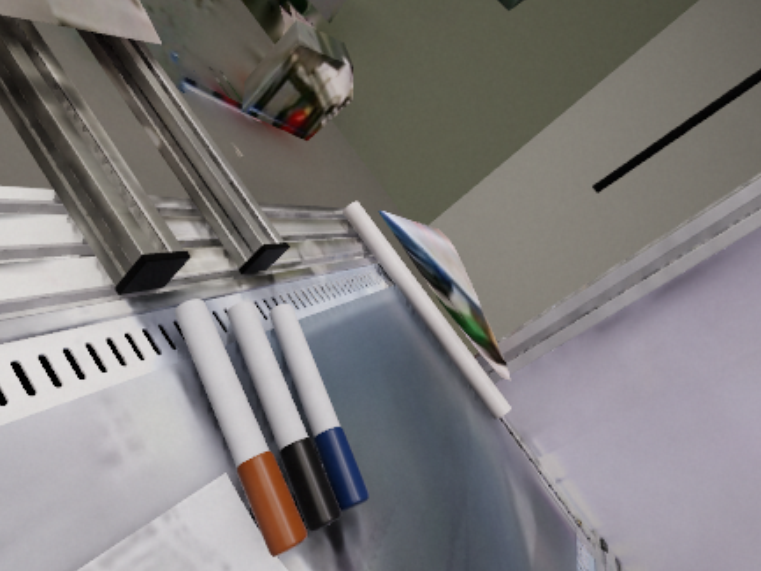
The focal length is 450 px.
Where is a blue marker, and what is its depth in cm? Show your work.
Pixel: (334, 448)
Opposite edges: (276, 305), (356, 505)
Size in the image = √((356 - 276)² + (505 - 305)²) = 215 px
Actual size ≈ 14.1 cm
Distance from the camera = focal length · actual size / size in the image = 450 · 14.1 / 215 = 29.5 cm
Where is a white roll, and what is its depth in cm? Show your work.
Pixel: (380, 246)
Opposite edges: (348, 205), (504, 415)
Size in the image = √((504 - 348)² + (415 - 205)²) = 262 px
Actual size ≈ 30.6 cm
Distance from the camera = focal length · actual size / size in the image = 450 · 30.6 / 262 = 52.6 cm
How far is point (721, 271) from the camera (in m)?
0.476
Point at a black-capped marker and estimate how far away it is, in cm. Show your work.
Pixel: (304, 452)
Opposite edges: (237, 303), (326, 524)
Size in the image = √((326 - 237)² + (524 - 303)²) = 238 px
Actual size ≈ 13.9 cm
Distance from the camera = focal length · actual size / size in the image = 450 · 13.9 / 238 = 26.3 cm
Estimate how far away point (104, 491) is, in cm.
18.4
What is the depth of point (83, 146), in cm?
24.9
